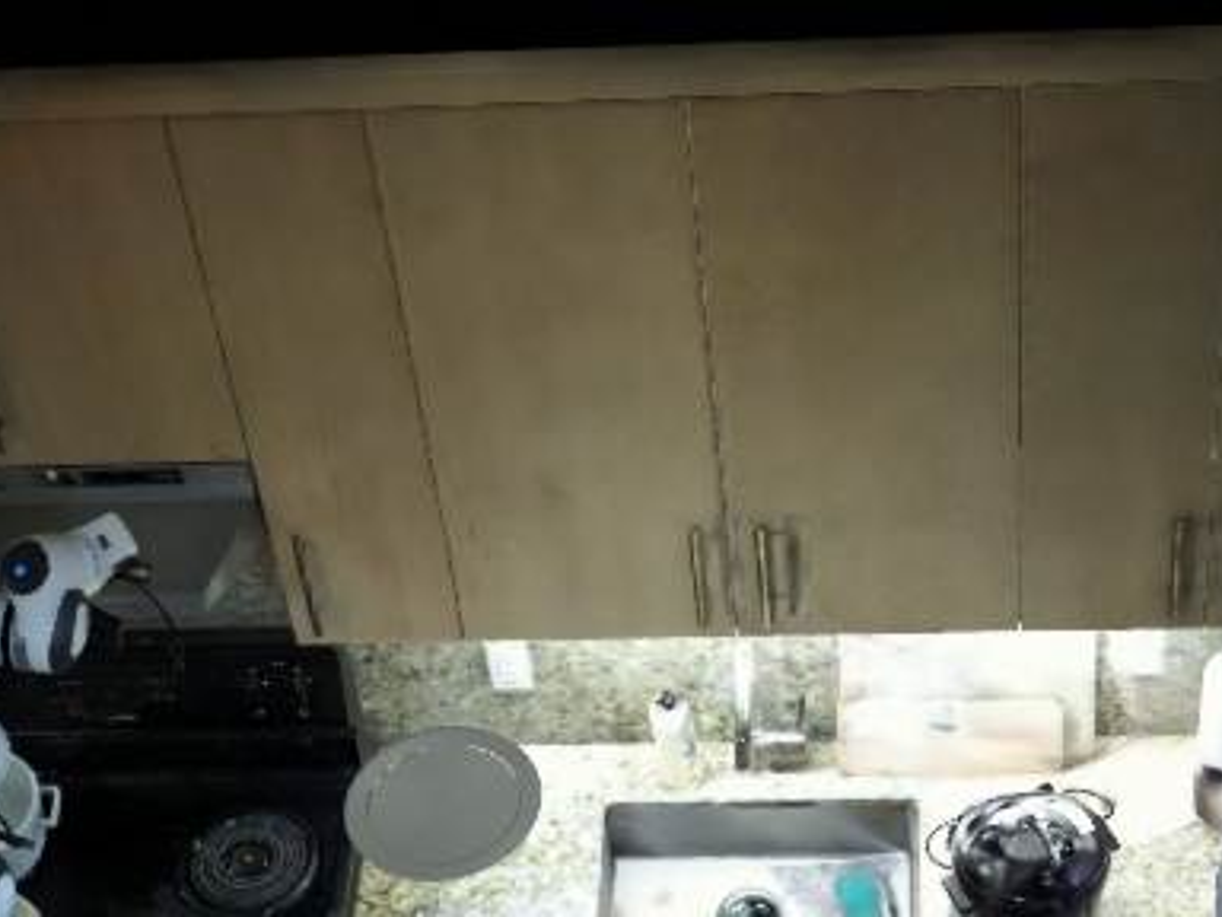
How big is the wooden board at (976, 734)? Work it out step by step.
True span ≈ 36.8 cm
Edge pixels: (837, 737), (1062, 733)
Apparent span = √((1062 − 837)² + (737 − 733)²) = 225 px
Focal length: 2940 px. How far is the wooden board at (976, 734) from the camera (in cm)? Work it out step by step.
Distance = focal length × true span ÷ apparent span = 2940 × 36.8 ÷ 225 = 480.9 cm
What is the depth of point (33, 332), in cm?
397.4
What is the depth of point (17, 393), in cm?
405.4
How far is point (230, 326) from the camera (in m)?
3.947
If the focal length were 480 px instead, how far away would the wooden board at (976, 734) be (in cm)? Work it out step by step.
Distance = focal length × true span ÷ apparent span = 480 × 36.8 ÷ 225 = 78.5 cm
